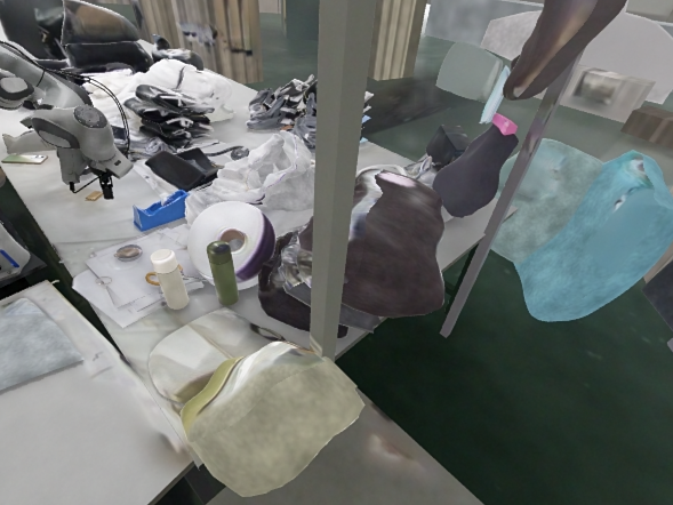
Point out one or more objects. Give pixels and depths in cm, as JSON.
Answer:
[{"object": "pale blue-grey rectangle", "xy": [15, 339], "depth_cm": 91.1}, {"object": "folded black pouch", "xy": [167, 166], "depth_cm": 161.0}, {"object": "white paper sheet", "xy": [125, 283], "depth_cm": 110.3}]

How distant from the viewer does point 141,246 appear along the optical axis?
1251 mm

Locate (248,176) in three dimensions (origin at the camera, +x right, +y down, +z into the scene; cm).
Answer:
(-32.3, -27.8, 131.0)

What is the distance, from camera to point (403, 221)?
91.2 cm

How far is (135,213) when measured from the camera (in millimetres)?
1316

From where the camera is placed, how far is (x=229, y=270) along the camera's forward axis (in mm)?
989

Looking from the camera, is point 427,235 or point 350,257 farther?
point 427,235

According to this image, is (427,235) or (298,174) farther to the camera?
(298,174)

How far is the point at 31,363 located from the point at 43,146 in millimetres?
1374

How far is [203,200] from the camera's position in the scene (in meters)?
1.382

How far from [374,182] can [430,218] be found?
0.207 m

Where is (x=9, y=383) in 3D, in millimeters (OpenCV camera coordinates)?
(-778, 315, 823)

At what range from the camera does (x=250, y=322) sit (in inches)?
39.85

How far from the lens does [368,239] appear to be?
821 mm

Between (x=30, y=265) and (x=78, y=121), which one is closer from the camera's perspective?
(x=78, y=121)

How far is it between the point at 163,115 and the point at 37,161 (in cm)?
60.5

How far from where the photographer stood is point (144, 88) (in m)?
1.887

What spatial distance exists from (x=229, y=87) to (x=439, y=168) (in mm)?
1467
